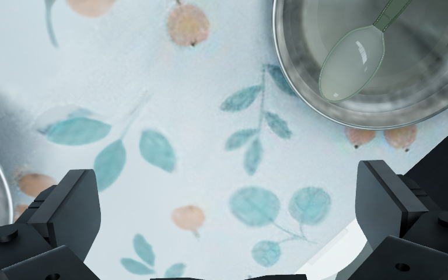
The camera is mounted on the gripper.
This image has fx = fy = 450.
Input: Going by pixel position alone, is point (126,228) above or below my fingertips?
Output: Below.
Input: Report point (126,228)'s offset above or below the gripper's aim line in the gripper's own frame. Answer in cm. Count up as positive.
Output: -9.2
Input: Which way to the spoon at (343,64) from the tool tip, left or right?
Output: right
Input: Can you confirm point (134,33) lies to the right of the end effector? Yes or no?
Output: No.
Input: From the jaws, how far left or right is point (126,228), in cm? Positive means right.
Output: -6.6
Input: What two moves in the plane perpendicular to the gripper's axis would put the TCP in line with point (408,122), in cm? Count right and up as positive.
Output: [11.1, -1.6]
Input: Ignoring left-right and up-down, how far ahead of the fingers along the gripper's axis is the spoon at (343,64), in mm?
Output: 127
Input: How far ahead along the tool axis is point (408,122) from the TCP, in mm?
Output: 120
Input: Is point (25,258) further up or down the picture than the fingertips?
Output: Down.
